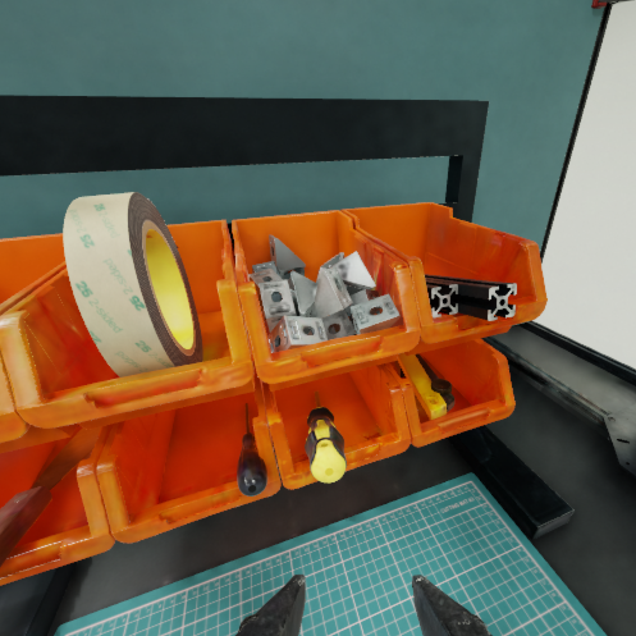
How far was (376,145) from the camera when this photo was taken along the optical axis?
29.6 centimetres

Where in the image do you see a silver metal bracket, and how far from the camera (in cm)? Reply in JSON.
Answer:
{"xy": [282, 330], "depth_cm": 18.5}

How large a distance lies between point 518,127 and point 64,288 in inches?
25.63

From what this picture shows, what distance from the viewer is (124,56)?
382 millimetres

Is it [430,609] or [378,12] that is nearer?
[430,609]

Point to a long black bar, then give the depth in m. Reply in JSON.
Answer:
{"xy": [40, 149], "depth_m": 0.253}

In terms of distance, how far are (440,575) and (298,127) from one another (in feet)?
1.422

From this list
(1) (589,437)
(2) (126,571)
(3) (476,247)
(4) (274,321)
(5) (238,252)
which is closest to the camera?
(4) (274,321)

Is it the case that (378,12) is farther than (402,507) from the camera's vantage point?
Yes

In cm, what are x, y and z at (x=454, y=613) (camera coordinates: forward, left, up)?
(7.4, -4.1, -8.7)

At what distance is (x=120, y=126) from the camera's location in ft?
0.843

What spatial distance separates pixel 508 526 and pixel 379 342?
0.287 m

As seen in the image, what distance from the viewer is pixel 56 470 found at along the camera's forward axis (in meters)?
0.252

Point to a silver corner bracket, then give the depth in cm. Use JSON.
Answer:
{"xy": [329, 283], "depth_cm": 19.5}

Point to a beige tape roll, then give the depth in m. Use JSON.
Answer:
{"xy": [105, 266], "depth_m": 0.151}

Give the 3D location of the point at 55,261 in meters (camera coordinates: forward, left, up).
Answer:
(0.275, 0.207, 0.041)

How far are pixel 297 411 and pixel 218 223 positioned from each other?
19.8 centimetres

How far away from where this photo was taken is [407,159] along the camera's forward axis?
18.94 inches

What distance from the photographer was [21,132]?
24.8 centimetres

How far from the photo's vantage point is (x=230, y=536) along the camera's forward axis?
32.2cm

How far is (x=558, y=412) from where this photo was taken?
0.415 metres
